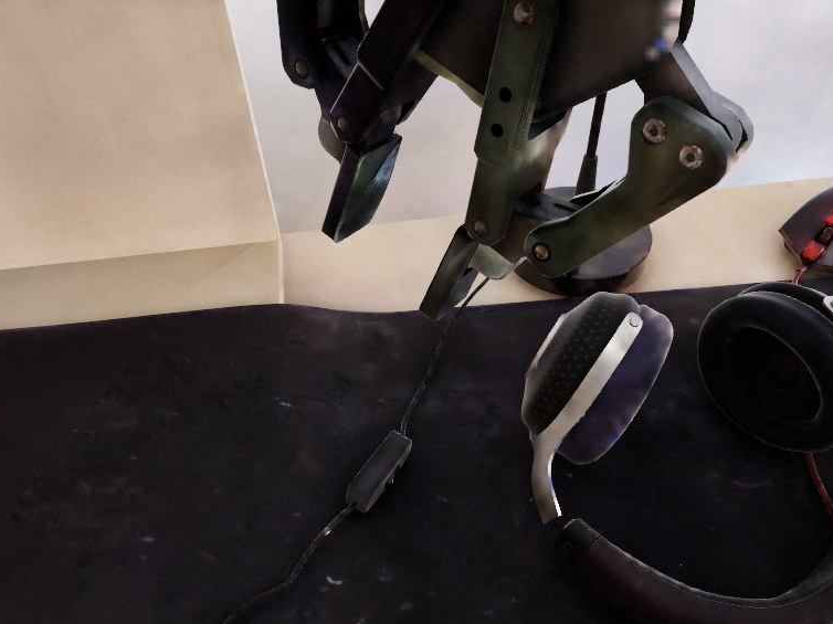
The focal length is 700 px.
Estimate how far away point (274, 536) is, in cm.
37.5
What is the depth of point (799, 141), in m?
1.031
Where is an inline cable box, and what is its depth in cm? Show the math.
Pixel: (382, 462)
Edges: (357, 503), (408, 438)
Span in pixels = sqrt((408 - 357)^2 + (503 - 438)^2) = 83 px
Actual span ≈ 4.9 cm
Distance from the camera = focal length * actual span / span in pixels = 700 * 4.9 / 83 = 41.3 cm
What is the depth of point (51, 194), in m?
0.485
